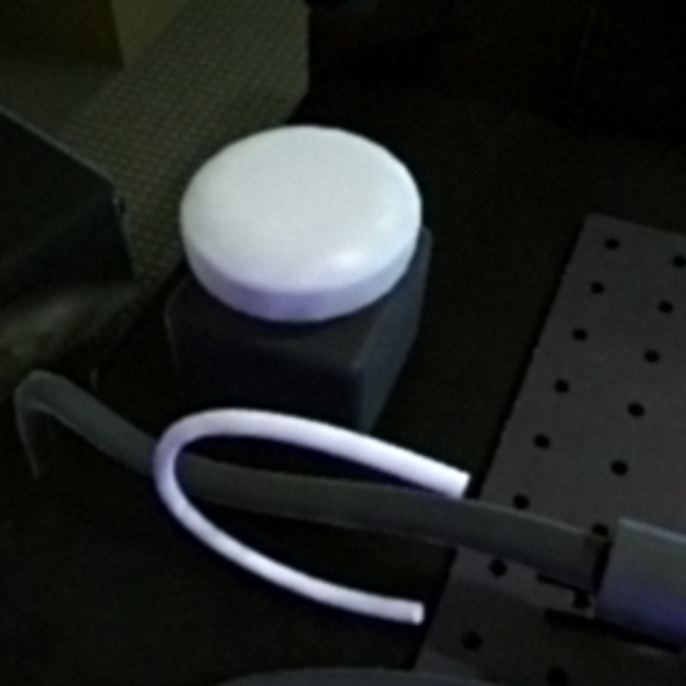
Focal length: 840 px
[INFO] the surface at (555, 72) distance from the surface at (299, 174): 0.23 m
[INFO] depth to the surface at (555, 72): 0.44 m
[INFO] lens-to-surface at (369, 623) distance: 0.26 m
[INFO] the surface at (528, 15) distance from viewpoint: 0.47 m
